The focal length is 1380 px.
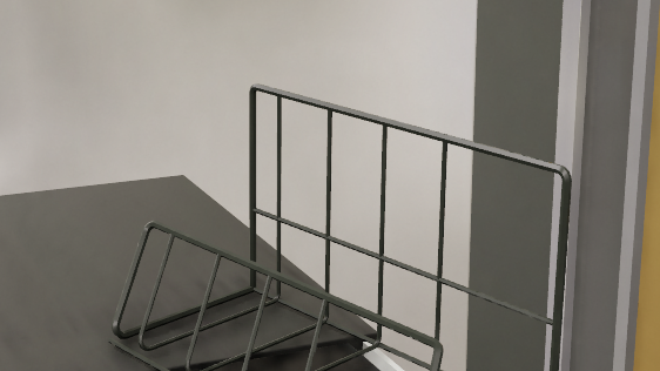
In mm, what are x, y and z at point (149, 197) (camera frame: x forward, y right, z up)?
(875, -114, -8)

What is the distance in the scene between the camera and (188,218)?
2.737ft

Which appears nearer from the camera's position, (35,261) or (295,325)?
(295,325)

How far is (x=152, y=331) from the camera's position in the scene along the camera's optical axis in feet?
2.182

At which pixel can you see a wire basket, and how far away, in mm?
(410, 334), 540 mm

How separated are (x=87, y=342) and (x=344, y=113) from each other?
16.3cm

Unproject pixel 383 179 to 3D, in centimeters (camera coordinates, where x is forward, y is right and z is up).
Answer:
(62.0, 2.4, 0.3)

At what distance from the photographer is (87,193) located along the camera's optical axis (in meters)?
0.884

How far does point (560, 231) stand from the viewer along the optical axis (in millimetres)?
544

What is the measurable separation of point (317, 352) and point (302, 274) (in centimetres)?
10.1

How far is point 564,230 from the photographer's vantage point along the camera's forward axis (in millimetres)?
543

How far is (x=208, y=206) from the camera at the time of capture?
0.860m

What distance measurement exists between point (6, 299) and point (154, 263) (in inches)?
3.49

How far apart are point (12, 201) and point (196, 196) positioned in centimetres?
11.5

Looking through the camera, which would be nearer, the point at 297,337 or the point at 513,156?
the point at 513,156

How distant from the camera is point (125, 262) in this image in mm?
759

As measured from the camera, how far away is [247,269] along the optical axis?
75.0cm
